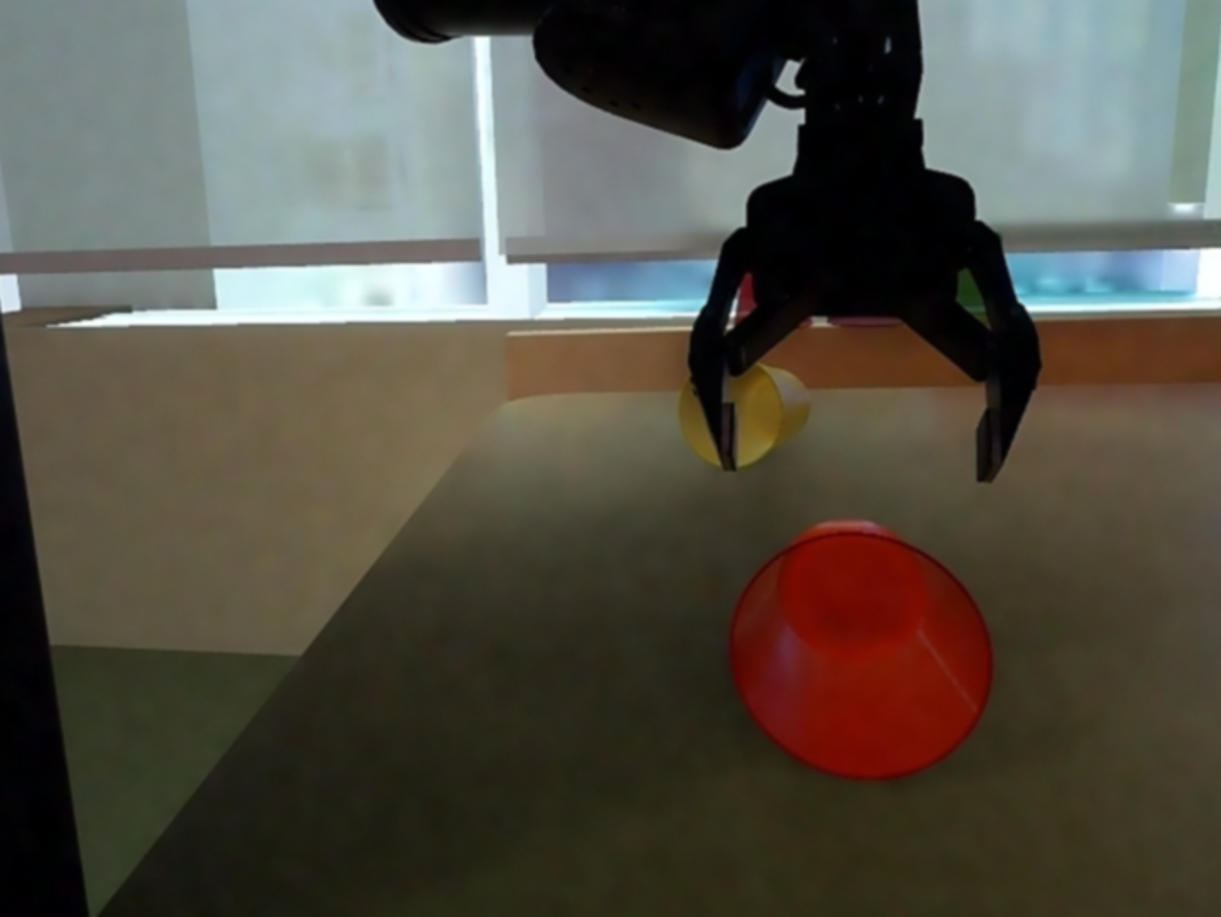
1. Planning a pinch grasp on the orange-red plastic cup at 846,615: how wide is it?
8 cm
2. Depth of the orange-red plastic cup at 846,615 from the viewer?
37 cm
